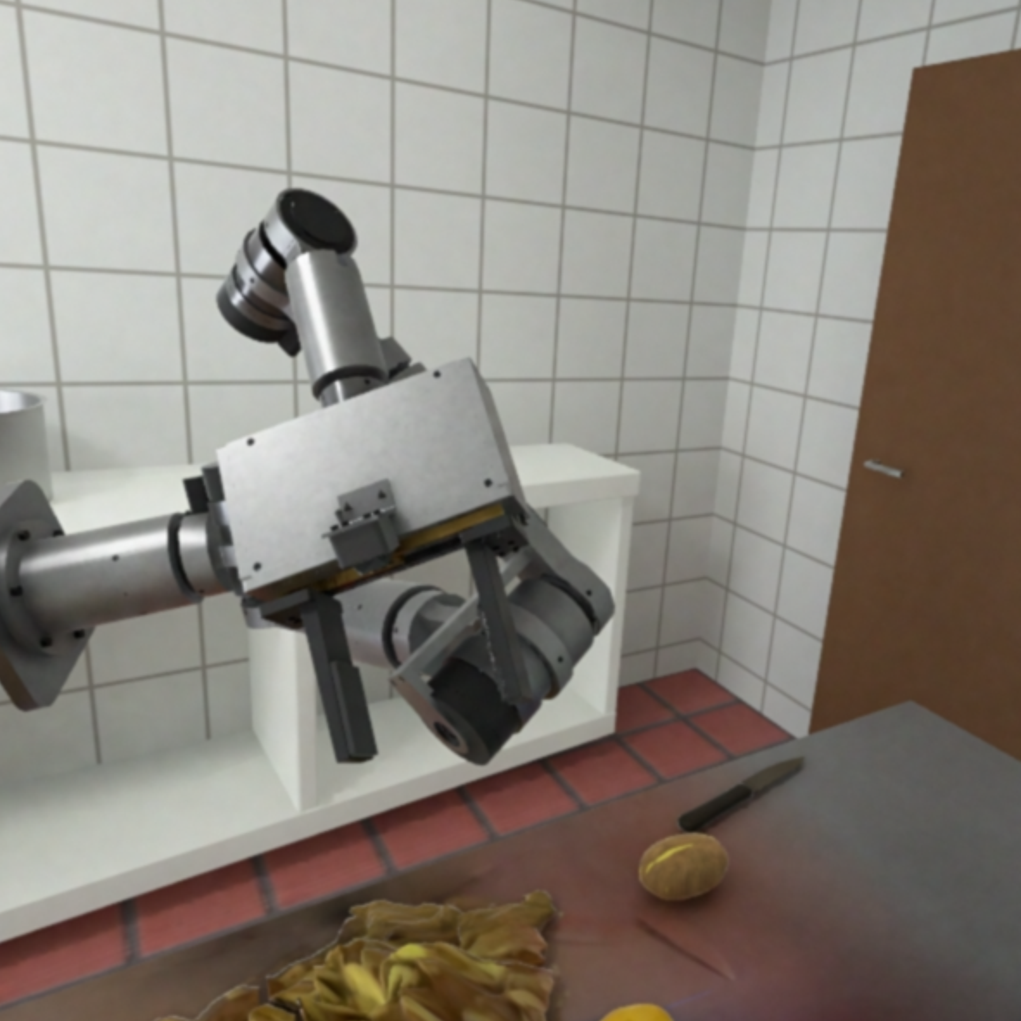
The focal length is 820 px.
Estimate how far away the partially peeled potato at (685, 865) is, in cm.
82.9
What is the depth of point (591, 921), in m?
0.772
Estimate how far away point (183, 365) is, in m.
1.940
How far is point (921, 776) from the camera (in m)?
1.045
